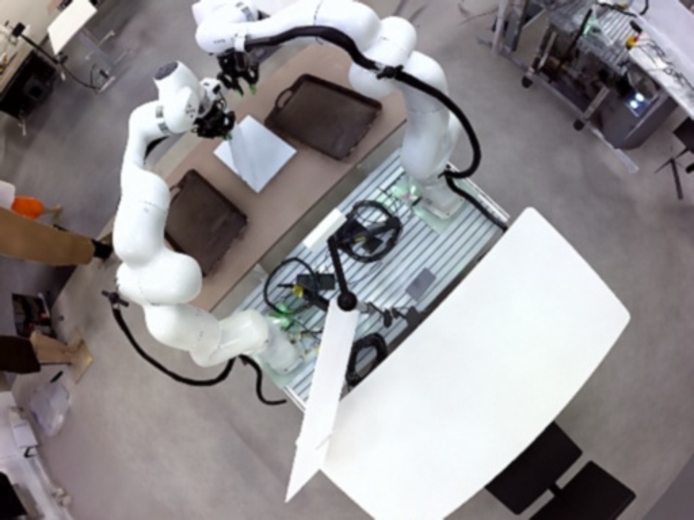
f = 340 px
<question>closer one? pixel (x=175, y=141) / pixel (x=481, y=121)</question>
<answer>pixel (x=481, y=121)</answer>
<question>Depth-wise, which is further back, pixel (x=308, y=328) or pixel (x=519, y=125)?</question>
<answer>pixel (x=519, y=125)</answer>
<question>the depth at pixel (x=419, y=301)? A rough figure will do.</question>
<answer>about 1.2 m</answer>
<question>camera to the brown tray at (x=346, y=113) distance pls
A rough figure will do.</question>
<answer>about 1.2 m</answer>
